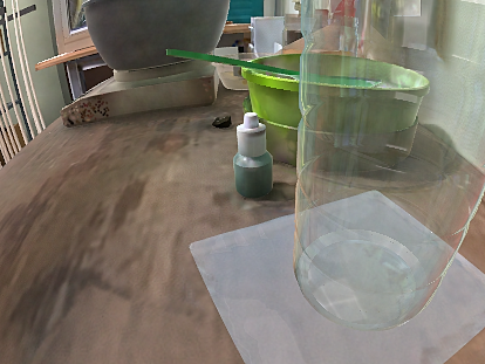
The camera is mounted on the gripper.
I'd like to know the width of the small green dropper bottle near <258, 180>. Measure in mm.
about 23 mm
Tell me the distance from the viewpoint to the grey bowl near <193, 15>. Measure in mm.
about 261 mm
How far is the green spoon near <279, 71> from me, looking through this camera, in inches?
about 8.3 in
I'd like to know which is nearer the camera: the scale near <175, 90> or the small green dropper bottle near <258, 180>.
the small green dropper bottle
